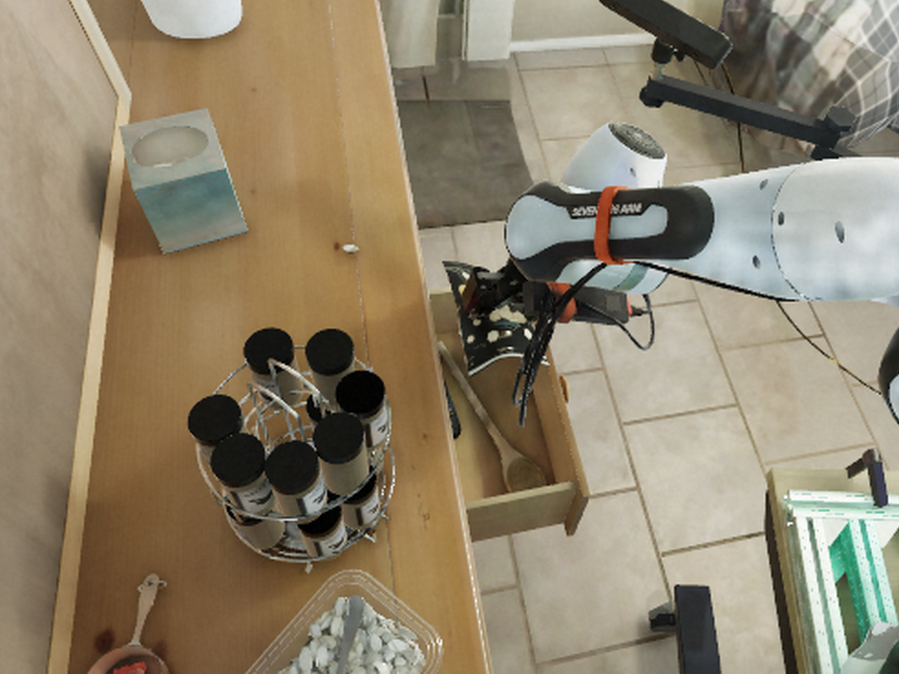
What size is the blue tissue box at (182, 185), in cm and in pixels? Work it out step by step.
Physical size ≈ 17.1 cm
Opposite edges: (161, 117), (201, 244)
Size in the image = √((201 − 161)² + (244 − 117)²) = 133 px
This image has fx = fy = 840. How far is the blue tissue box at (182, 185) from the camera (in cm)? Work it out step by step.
Distance = focal length × physical size / size in the image = 840 × 17.1 / 133 = 108.0 cm
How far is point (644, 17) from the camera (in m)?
0.966
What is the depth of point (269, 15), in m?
1.415
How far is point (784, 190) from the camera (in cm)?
63.0
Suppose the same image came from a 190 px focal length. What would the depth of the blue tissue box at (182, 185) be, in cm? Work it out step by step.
Distance = focal length × physical size / size in the image = 190 × 17.1 / 133 = 24.4 cm
